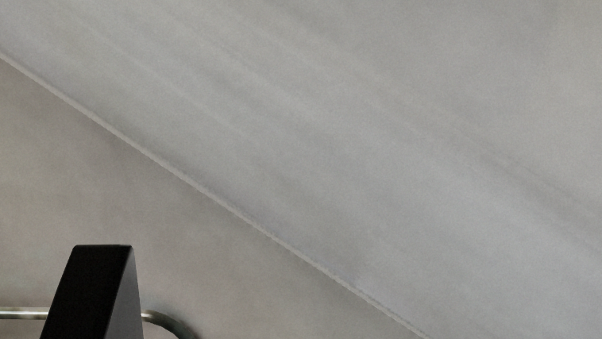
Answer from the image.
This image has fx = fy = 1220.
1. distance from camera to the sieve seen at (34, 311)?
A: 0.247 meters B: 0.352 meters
B
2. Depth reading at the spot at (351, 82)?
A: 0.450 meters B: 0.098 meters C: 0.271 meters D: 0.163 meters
C
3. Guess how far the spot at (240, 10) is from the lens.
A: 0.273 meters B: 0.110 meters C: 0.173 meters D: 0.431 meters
A
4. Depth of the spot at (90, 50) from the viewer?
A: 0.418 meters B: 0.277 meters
B
